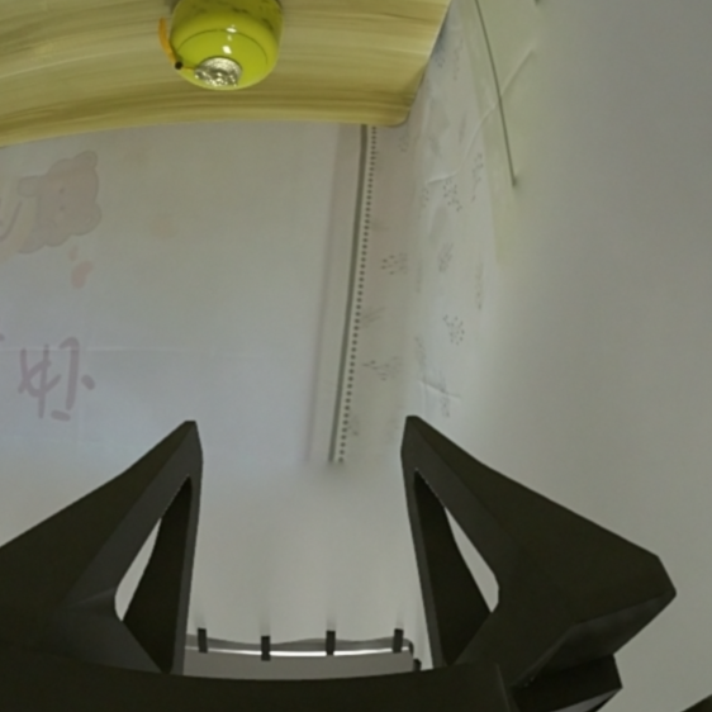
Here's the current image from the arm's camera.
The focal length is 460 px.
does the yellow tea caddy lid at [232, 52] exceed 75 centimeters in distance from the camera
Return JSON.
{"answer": false}

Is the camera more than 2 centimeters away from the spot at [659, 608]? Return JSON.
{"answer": true}

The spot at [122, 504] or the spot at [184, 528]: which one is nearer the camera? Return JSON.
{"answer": "spot at [122, 504]"}

